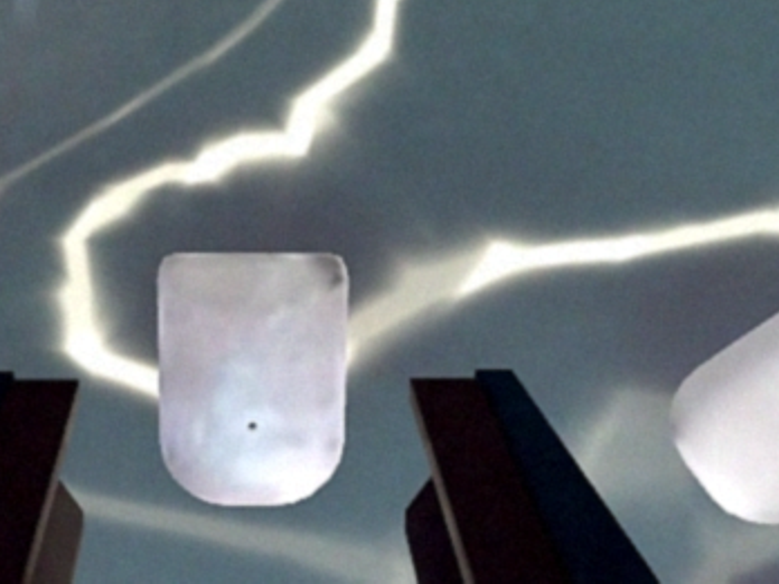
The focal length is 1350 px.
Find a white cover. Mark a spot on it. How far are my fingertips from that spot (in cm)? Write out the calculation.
Where the fingertips would meet: pixel (244, 451), depth ≈ 15.7 cm
White cover: pixel (283, 372), depth ≈ 15.9 cm
Ahead = object depth − fingertip depth = 15.9 − 15.7 = 0.2 cm
Right of the fingertips ≈ 0.5 cm
Down from the fingertips ≈ -0.9 cm
Straight-line distance = √(ahead² + right² + down²) = √(0.2² + 0.5² + (-0.9)²) = 1.0 cm
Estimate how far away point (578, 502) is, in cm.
12.3
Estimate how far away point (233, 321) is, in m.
0.158
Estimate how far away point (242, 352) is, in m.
0.159
